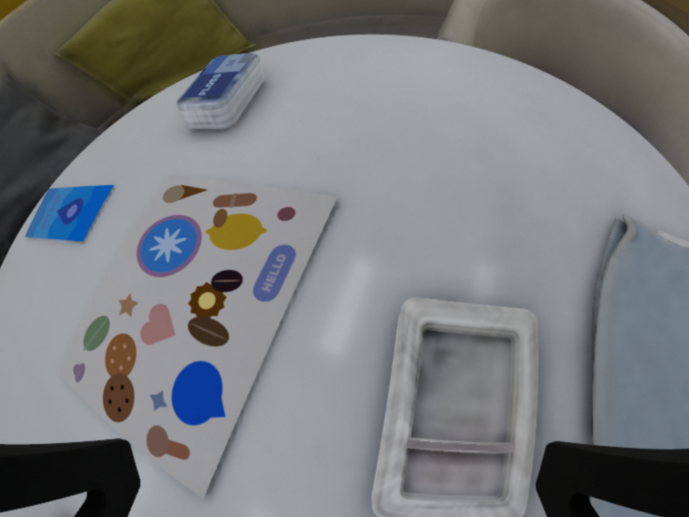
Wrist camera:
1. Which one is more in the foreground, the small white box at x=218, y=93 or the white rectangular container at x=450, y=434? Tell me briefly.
Pretty sure it's the white rectangular container.
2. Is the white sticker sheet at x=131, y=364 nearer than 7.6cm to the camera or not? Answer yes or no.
No
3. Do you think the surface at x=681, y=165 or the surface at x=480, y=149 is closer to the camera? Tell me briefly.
The surface at x=480, y=149, by the look of it.
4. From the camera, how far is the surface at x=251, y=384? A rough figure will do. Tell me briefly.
That's 18cm.
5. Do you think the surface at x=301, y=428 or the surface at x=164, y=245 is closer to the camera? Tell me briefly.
That's the surface at x=301, y=428.
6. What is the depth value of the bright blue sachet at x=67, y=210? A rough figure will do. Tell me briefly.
Approximately 26cm.
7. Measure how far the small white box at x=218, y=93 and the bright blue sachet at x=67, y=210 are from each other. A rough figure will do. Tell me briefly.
~19cm
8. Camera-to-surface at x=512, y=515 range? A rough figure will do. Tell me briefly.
Depth: 12cm.
